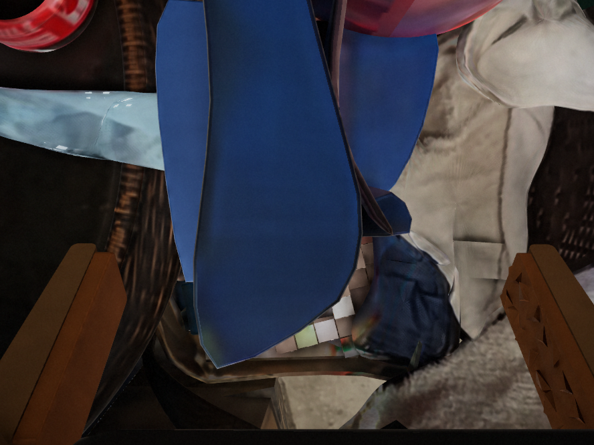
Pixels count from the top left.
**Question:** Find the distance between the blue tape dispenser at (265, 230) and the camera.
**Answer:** 9.2 centimetres, roughly.

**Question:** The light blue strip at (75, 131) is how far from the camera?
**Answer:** Looks like 40.9 centimetres.

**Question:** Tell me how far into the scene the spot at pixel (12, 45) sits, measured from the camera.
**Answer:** The depth is 39.2 centimetres.

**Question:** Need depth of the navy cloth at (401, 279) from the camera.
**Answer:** That's 54.8 centimetres.

